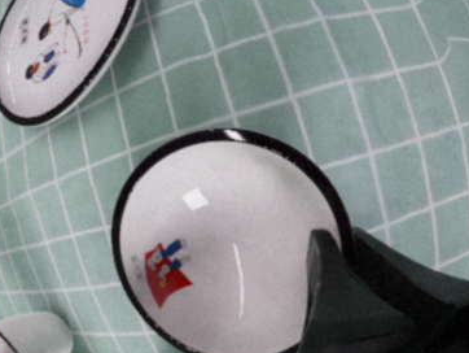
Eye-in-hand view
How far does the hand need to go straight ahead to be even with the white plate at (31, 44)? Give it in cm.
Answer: 12 cm forward.
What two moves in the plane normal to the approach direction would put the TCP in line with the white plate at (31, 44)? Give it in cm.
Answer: Move the gripper 24 cm to the left and 12 cm up.
